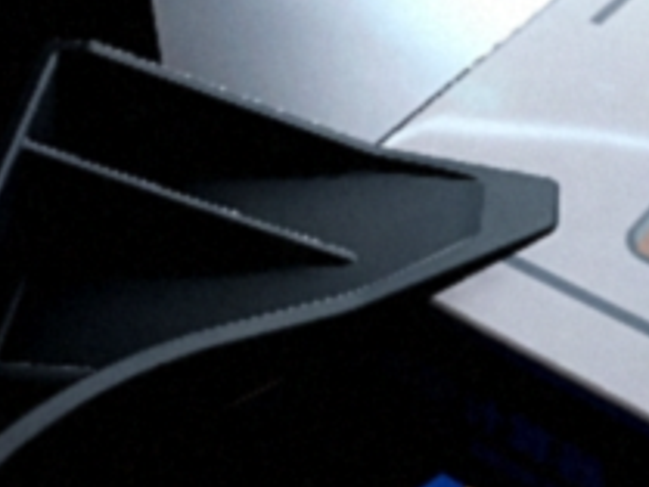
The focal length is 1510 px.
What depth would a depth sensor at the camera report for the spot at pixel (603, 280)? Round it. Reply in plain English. From the viewpoint of this photo, the spot at pixel (603, 280) is 21cm away.
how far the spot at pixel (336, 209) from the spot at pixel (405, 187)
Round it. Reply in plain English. Going straight from the spot at pixel (336, 209) to the spot at pixel (405, 187) covers 1cm.
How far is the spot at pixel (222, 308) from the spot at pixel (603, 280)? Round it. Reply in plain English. The distance separating the spot at pixel (222, 308) and the spot at pixel (603, 280) is roughly 5cm.
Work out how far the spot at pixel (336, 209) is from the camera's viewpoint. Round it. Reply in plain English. The distance between the lens and the spot at pixel (336, 209) is 22cm.
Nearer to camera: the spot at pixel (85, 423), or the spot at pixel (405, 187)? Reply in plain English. Looking at the spot at pixel (85, 423) and the spot at pixel (405, 187), the camera sits closer to the spot at pixel (85, 423).
